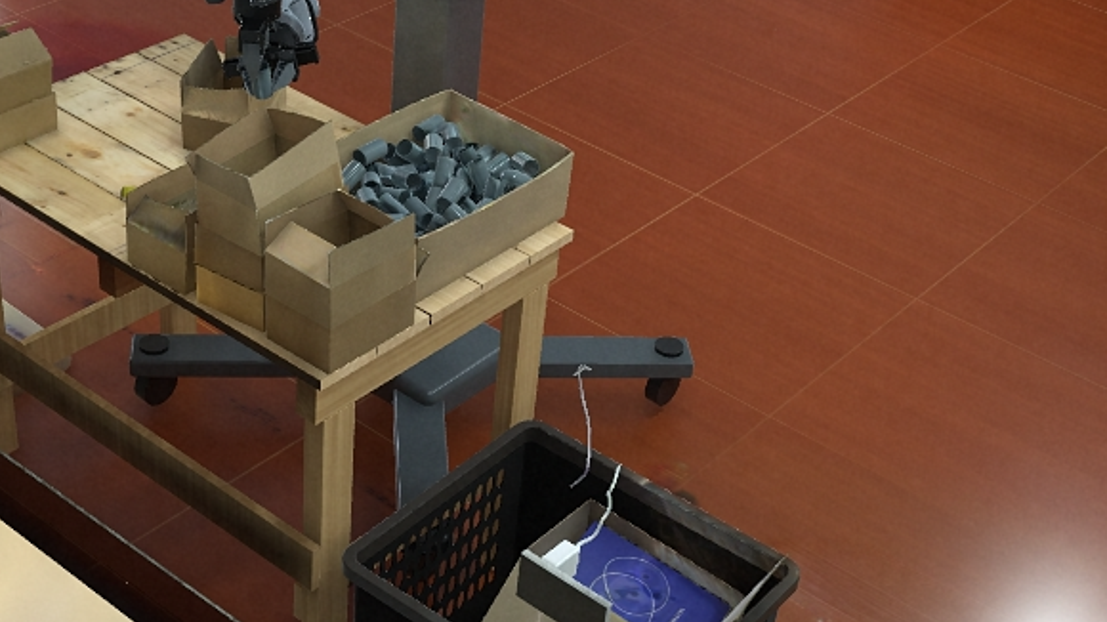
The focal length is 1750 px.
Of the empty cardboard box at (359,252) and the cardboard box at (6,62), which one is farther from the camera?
The cardboard box.
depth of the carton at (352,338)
2.34 m.
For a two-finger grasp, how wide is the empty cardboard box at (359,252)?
0.22 m.
